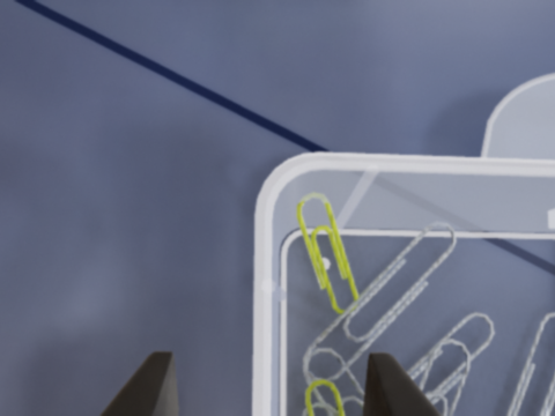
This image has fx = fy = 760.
The surface at 368,336 from the surface at 354,138, distance (millimeters)? Just the number. -> 46
The surface at 227,239 from the surface at 30,254, distance (millimeters)? Just the number. -> 43
The surface at 223,340 from the surface at 152,123, distance (millimeters)? Just the number. -> 51
What's the depth of the surface at 354,138 in this frame (millimeters)? Just the number. -> 178
For this image, determine the depth of the surface at 30,254. (Unit: millimeters) Just the number. -> 165
The surface at 368,336 is how far from the camera (millimeters)? Just the number. -> 166
